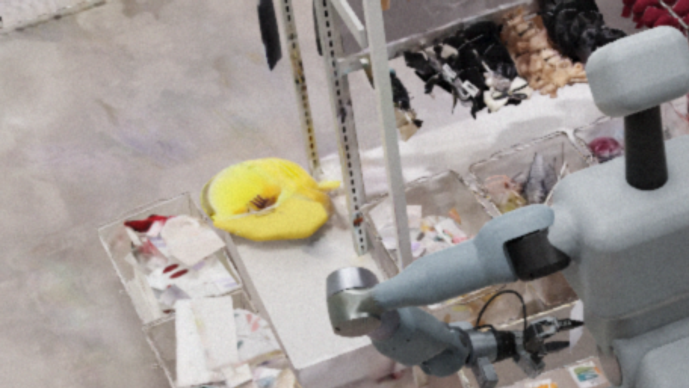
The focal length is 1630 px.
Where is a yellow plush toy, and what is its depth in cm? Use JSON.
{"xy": [283, 206], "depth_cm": 376.4}
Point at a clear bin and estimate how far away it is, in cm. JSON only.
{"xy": [185, 201], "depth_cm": 384.4}
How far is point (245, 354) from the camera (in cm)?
344.9
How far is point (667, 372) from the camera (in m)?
2.901
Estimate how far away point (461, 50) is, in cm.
326.8
